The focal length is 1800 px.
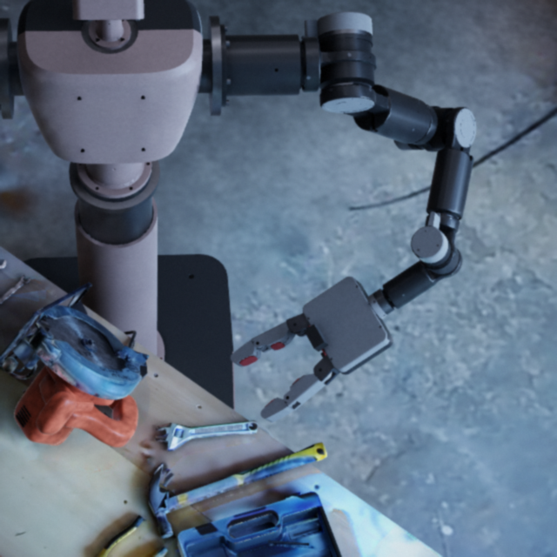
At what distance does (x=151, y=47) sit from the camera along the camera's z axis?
2898 millimetres

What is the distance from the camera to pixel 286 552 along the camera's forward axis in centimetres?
315.8

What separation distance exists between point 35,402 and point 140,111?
561 millimetres

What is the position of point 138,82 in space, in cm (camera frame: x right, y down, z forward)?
(-22.4, -31.4, 288.0)

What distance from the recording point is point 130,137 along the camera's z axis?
3.014 meters

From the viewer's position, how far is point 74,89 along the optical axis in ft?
9.460

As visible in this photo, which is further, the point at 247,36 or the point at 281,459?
the point at 281,459

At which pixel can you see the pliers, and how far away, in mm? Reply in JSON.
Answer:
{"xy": [124, 532], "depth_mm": 3150}

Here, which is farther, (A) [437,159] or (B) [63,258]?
(B) [63,258]

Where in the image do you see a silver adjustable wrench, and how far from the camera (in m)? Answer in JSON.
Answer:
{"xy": [177, 434], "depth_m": 3.254}

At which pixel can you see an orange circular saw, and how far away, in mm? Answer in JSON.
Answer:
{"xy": [61, 333], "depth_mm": 3136}

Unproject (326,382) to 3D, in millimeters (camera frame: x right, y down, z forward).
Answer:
(86, 186, 3216)

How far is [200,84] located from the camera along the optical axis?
2981mm

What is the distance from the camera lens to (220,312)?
398.6 centimetres

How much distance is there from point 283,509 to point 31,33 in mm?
935

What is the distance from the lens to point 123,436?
3.127 meters

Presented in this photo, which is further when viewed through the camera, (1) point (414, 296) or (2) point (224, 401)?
(2) point (224, 401)

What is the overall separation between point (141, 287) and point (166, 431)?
384 mm

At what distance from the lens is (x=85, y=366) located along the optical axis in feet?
10.037

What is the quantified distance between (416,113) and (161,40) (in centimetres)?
48.4
